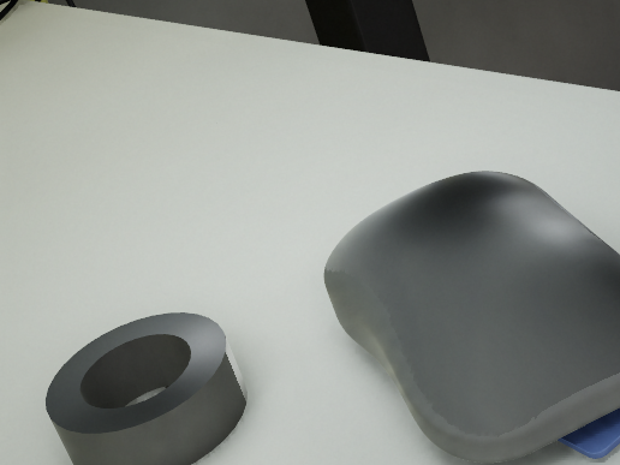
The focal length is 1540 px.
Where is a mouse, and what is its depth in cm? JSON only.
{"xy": [561, 344], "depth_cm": 36.3}
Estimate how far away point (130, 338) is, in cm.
43.2
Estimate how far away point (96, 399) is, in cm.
42.7
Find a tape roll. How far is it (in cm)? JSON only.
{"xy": [105, 374], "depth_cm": 43.0}
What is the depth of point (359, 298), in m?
0.399
